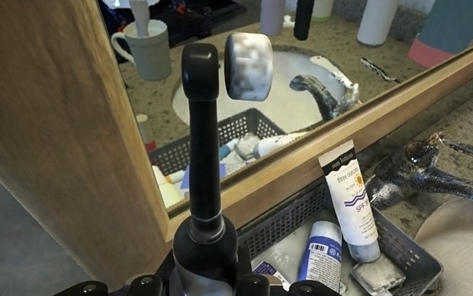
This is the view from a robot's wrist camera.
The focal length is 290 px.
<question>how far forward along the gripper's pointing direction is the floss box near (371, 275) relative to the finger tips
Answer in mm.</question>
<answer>184</answer>
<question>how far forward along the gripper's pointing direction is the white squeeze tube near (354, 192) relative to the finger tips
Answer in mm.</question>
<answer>185</answer>
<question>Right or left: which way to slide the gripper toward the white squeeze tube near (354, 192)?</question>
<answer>right</answer>
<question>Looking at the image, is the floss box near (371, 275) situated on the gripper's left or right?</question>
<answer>right</answer>
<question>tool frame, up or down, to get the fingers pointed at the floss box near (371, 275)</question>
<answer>down</answer>
